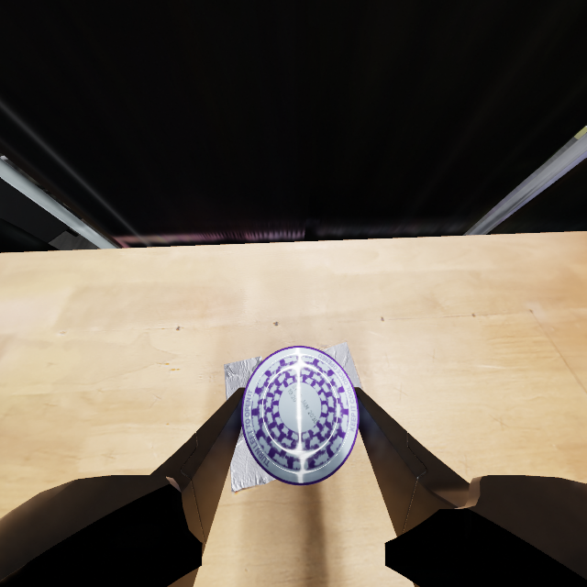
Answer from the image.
The point at (72, 61) is at a depth of 29.1 cm.
The point at (297, 171) is at a depth of 42.2 cm.
The point at (448, 570) is at a depth of 0.9 cm.
The point at (30, 93) is at a depth of 31.7 cm.
The point at (224, 542) is at a depth of 16.8 cm.
The point at (141, 93) is at a depth of 31.5 cm.
In this image, the depth of the point at (315, 357) is roughly 11.0 cm.
